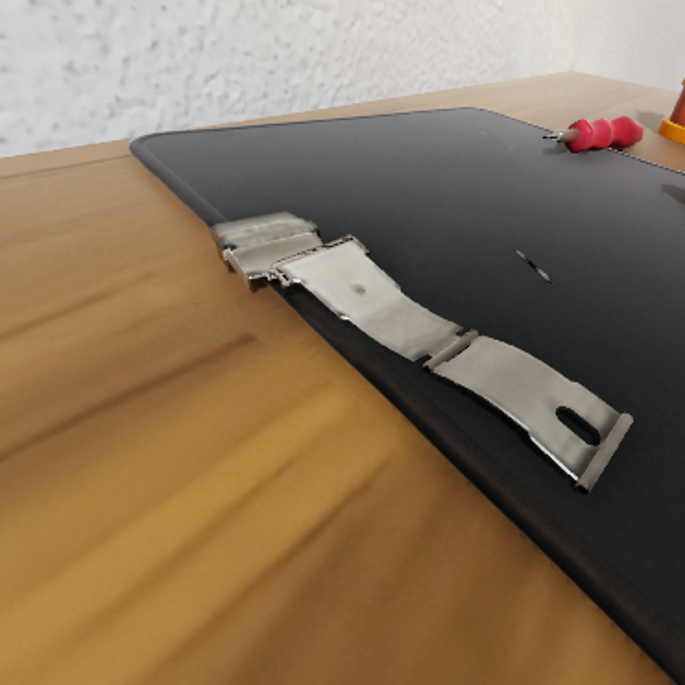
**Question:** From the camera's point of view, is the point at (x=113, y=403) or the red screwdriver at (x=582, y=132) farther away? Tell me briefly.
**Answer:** It would be the red screwdriver at (x=582, y=132).

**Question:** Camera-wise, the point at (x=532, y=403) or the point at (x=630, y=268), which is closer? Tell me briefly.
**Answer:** Looks like the point at (x=532, y=403).

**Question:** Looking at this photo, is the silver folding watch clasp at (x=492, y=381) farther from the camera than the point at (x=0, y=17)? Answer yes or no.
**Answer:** No.

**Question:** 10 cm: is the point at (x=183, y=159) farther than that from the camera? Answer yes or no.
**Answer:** Yes.

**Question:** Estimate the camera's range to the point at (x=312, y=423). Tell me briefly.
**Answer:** Estimated at 7.7 cm.

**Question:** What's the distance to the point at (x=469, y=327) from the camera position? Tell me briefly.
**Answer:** Roughly 9.1 cm from the viewpoint.

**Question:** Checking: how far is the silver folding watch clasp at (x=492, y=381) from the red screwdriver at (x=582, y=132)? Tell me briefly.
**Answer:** Close to 19.0 cm.

